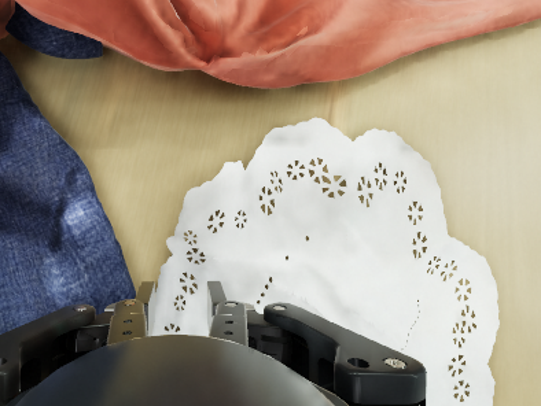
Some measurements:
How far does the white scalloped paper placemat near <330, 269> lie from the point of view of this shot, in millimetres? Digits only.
233
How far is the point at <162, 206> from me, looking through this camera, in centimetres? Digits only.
22.2
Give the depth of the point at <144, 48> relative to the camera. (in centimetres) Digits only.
18.0
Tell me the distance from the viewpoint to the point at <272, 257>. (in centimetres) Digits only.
22.1
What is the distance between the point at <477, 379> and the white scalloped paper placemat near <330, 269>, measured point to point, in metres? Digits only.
0.122
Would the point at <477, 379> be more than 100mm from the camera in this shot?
yes
